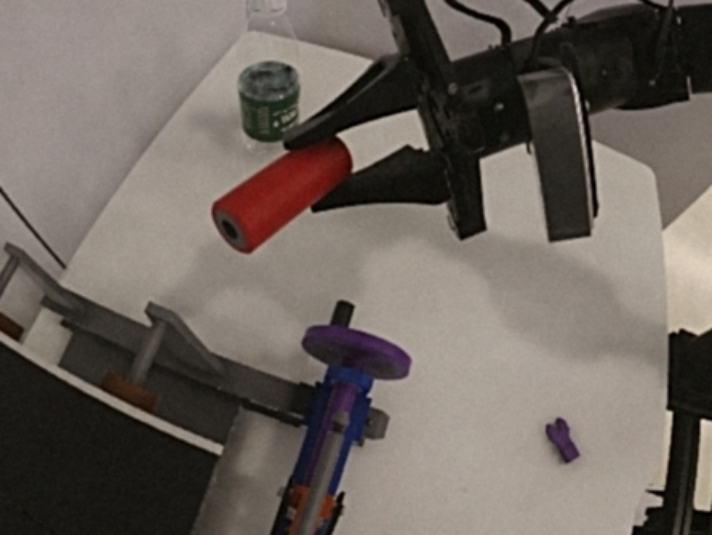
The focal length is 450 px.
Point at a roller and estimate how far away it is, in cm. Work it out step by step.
Pixel: (300, 176)
Edges: (222, 235), (345, 142)
Size in the image = sqrt((345 - 222)^2 + (235 - 142)^2) = 154 px
True size ≈ 7.9 cm
Distance from the camera = focal length * true size / size in the image = 450 * 7.9 / 154 = 23.1 cm
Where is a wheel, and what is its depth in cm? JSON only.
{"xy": [365, 359], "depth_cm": 26.9}
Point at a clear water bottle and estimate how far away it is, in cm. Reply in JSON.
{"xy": [264, 68], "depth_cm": 34.6}
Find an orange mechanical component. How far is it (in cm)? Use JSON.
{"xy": [312, 506], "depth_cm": 17.0}
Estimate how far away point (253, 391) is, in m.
0.286
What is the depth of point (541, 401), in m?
0.345
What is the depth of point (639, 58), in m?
0.210
